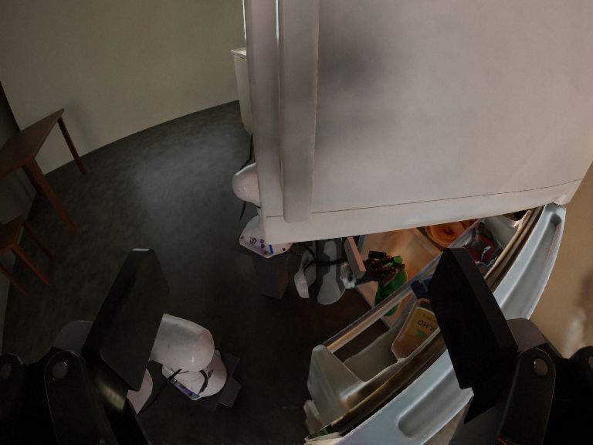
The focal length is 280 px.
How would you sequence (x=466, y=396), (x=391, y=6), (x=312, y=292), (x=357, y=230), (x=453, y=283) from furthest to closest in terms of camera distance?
(x=312, y=292) → (x=357, y=230) → (x=466, y=396) → (x=391, y=6) → (x=453, y=283)

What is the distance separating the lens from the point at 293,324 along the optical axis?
1311 millimetres

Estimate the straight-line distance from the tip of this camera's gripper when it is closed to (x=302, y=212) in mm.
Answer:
105

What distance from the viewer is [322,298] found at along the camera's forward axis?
0.701 meters

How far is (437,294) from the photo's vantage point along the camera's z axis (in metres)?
0.079

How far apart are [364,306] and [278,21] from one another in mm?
1406

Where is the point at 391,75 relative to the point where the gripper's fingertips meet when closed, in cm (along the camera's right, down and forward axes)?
(6.7, -11.3, 8.1)

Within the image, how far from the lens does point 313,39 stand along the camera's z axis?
11.6 cm

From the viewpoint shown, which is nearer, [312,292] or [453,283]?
[453,283]

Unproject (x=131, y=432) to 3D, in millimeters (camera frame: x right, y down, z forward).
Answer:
(-40, 51, 46)

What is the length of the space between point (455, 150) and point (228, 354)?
2.795ft

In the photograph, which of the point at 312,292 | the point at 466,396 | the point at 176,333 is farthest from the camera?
the point at 312,292

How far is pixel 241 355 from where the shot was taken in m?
1.195

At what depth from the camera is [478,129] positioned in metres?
0.213

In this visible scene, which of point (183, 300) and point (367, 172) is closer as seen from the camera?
point (367, 172)

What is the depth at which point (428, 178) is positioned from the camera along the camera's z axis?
0.249m

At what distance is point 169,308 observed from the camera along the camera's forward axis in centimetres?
136.6

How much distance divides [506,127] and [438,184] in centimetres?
9.7

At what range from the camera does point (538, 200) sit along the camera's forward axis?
32.1 cm

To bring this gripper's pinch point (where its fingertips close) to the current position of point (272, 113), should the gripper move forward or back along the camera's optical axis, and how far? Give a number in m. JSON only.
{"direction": "forward", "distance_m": 0.094}

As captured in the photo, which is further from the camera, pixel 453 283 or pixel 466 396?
pixel 466 396

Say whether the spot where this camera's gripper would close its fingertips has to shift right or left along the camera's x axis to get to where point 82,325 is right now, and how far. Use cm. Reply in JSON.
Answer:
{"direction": "left", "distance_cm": 5.5}

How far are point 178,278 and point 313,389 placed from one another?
1.298 metres

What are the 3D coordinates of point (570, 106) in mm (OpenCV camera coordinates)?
(328, -139, 198)

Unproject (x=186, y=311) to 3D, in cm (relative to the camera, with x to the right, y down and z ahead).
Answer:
(-58.4, 47.4, 135.7)

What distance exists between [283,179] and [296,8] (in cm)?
10.2

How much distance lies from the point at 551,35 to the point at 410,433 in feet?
1.301
